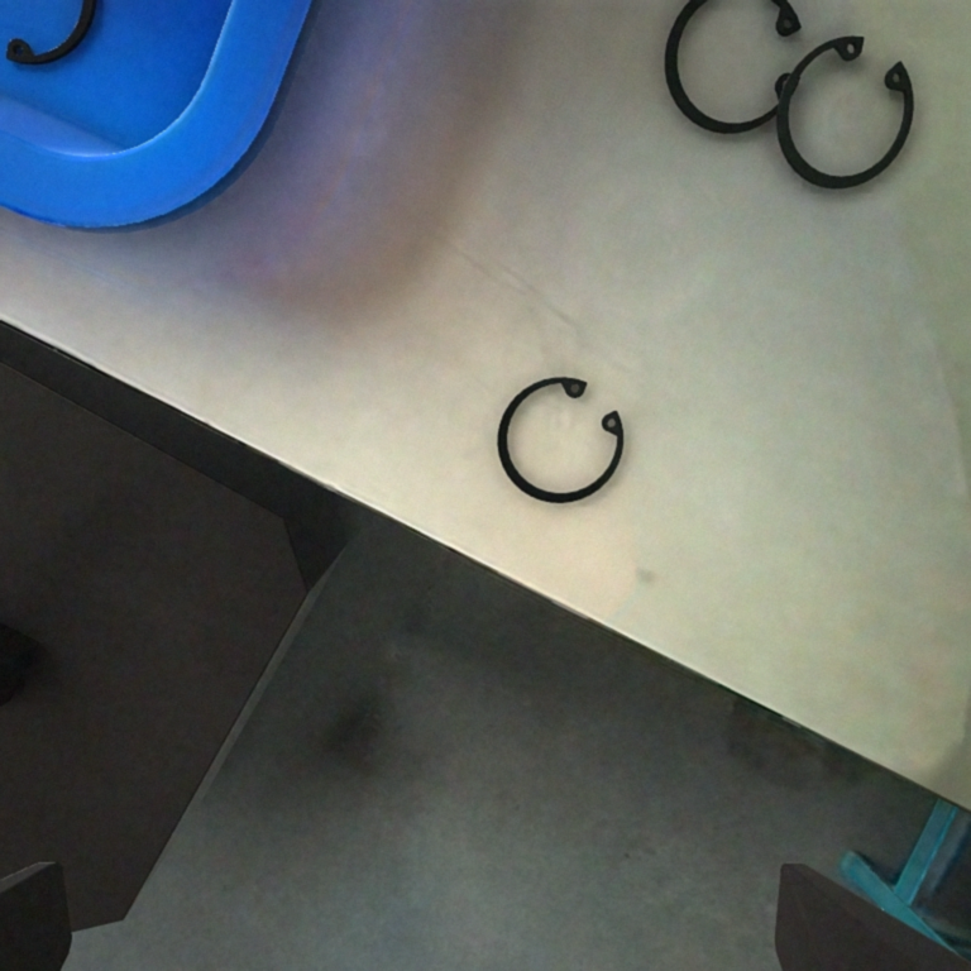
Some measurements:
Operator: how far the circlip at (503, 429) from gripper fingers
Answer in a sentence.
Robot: The distance separating the circlip at (503, 429) from the fingertips is 4.7 inches.
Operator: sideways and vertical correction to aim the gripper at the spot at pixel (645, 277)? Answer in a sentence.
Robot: Before approaching the spot at pixel (645, 277), the arm must first move 2.1 inches right and 3.9 inches up.
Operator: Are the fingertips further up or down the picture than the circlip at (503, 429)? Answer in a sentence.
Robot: The fingertips are further down in the picture.
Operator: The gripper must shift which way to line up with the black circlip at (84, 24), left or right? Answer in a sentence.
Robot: With respect to the fingers, the black circlip at (84, 24) is located on the left.
